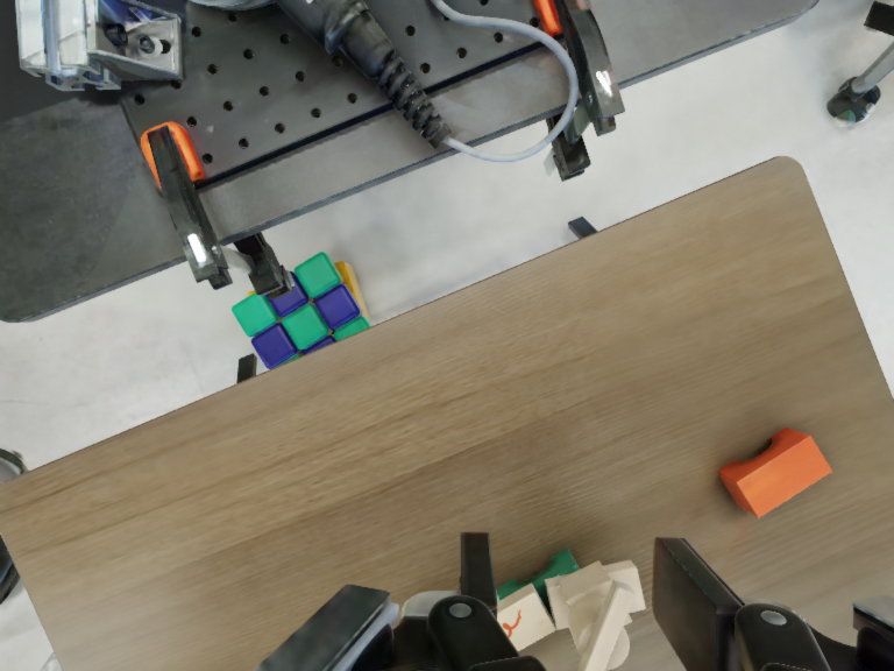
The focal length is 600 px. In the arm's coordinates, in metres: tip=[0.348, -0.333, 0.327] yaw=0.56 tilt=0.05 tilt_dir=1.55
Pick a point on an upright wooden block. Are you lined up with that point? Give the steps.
Upright wooden block: at (589, 606)
Spot straight below the gripper: (488, 407)
Error right in the image: about 0.054 m
Error up in the image: about -0.101 m
Image right, in the arm's axes = (cos(yaw), sin(yaw)) = (cos(0.56), sin(0.56)) = (0.847, 0.531)
Image up, in the arm's axes = (-sin(yaw), cos(yaw)) = (-0.531, 0.847)
Move = error right * image right + error up * image up = 0.054 * (0.847, 0.531) + (-0.101) * (-0.531, 0.847) = (0.099, -0.057) m
Target = tip + move = (0.348, -0.333) + (0.099, -0.057) = (0.447, -0.390) m
Length of the move = sqrt(0.099^2 + (-0.057)^2) = 0.114 m
Lined up (within 0.02 m)? 0.114 >= 0.02, so no
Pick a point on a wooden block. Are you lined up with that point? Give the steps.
Wooden block: at (573, 585)
Spot straight below the gripper: (488, 407)
Error right in the image: about 0.050 m
Error up in the image: about -0.101 m
Image right, in the arm's axes = (cos(yaw), sin(yaw)) = (cos(0.56), sin(0.56)) = (0.847, 0.531)
Image up, in the arm's axes = (-sin(yaw), cos(yaw)) = (-0.531, 0.847)
Move = error right * image right + error up * image up = 0.050 * (0.847, 0.531) + (-0.101) * (-0.531, 0.847) = (0.096, -0.059) m
Target = tip + move = (0.348, -0.333) + (0.096, -0.059) = (0.444, -0.392) m
Length of the move = sqrt(0.096^2 + (-0.059)^2) = 0.113 m
Lined up (within 0.02 m)? 0.113 >= 0.02, so no
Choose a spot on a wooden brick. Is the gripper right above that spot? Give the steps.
Wooden brick: at (605, 624)
Spot straight below the gripper: (488, 407)
Error right in the image: about 0.056 m
Error up in the image: about -0.097 m
Image right, in the arm's axes = (cos(yaw), sin(yaw)) = (cos(0.56), sin(0.56)) = (0.847, 0.531)
Image up, in the arm's axes = (-sin(yaw), cos(yaw)) = (-0.531, 0.847)
Move = error right * image right + error up * image up = 0.056 * (0.847, 0.531) + (-0.097) * (-0.531, 0.847) = (0.099, -0.052) m
Target = tip + move = (0.348, -0.333) + (0.099, -0.052) = (0.447, -0.385) m
Length of the move = sqrt(0.099^2 + (-0.052)^2) = 0.112 m
Lined up (within 0.02 m)? 0.112 >= 0.02, so no
